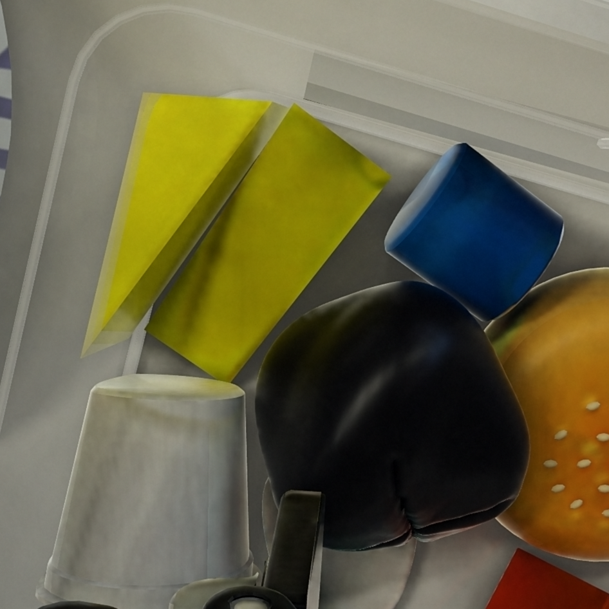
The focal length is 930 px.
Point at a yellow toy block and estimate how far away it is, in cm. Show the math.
Position in the image: (221, 329)
Opposite edges: (218, 216), (308, 283)
Span in the image = sqrt((308 - 218)^2 + (283 - 216)^2) = 112 px
Real span ≈ 2.4 cm
Depth = focal length * real span / span in the image = 930 * 2.4 / 112 = 19.9 cm
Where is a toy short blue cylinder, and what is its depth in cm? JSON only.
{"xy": [467, 243], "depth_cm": 19.5}
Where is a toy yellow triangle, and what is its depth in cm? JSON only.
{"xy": [188, 190], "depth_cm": 19.0}
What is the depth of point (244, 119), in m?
0.187
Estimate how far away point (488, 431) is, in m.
0.184
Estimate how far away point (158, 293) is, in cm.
21.9
